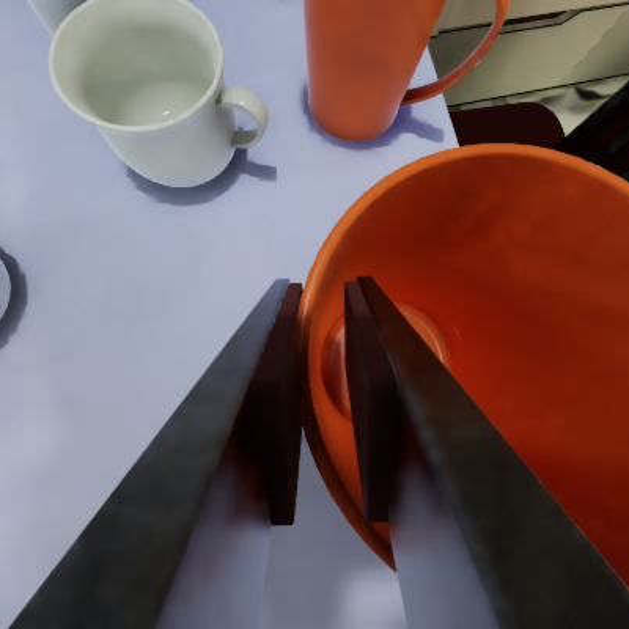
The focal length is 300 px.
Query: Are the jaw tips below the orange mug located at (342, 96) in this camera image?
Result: Yes.
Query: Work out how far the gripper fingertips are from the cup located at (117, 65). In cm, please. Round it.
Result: Approx. 22 cm.
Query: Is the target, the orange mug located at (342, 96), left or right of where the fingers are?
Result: Right.
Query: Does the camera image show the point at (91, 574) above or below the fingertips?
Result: Below.
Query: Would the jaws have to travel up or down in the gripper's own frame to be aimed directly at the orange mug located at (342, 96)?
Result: Up.
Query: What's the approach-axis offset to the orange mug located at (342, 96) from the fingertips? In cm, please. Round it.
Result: Approx. 16 cm.
